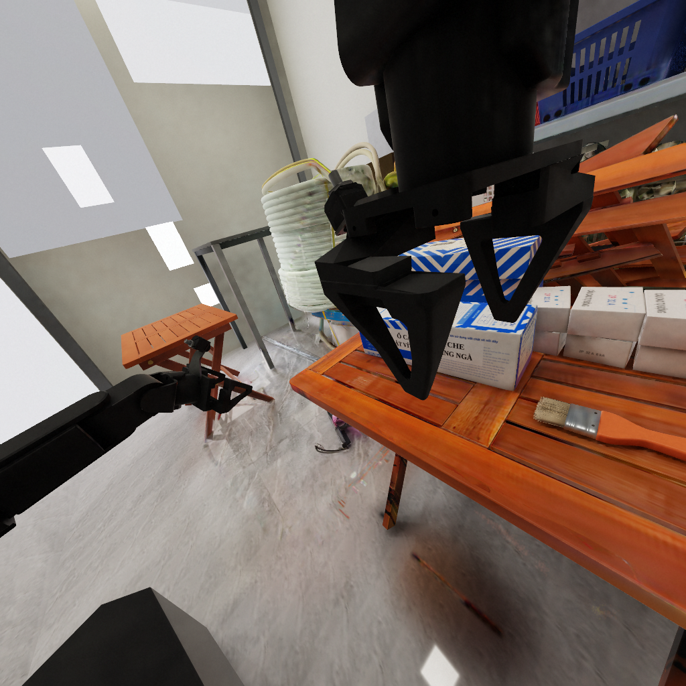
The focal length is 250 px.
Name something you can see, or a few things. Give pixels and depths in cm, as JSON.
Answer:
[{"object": "orange handled paint brush", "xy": [632, 435], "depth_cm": 21.7}, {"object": "breaker box", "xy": [590, 303], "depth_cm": 30.2}]

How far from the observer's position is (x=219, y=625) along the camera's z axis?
0.575 meters

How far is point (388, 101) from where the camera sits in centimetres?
10.8

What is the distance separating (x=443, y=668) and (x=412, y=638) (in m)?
0.059

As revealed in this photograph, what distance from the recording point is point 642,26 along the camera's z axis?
51.1 cm

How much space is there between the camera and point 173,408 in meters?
0.448

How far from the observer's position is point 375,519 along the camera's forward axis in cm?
68.5

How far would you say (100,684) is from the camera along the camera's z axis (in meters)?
0.359

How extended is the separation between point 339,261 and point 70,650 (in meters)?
0.743

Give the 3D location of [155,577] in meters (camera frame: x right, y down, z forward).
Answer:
(-0.519, 0.651, 0.698)

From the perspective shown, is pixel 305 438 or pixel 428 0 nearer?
pixel 428 0

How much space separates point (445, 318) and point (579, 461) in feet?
0.789

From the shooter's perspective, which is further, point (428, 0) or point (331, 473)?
point (331, 473)

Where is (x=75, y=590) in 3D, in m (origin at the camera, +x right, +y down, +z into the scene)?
(-0.768, 0.711, 0.722)

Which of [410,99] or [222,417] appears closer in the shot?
[410,99]

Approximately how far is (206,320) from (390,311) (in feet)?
3.811

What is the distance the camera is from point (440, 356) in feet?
0.367

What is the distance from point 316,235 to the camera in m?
1.043
